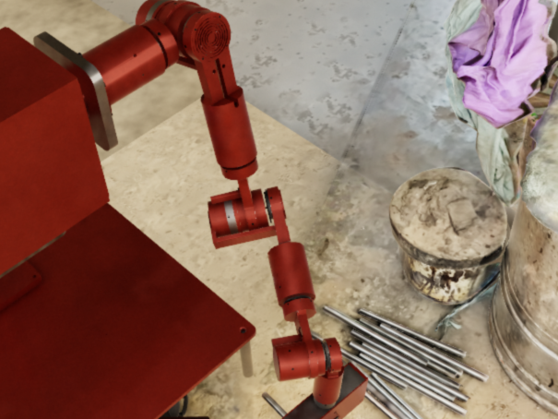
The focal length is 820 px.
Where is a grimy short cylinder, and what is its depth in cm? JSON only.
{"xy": [458, 223], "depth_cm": 157.4}
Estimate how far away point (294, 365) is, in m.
1.211
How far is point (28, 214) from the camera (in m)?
1.084
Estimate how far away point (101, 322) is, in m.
1.422
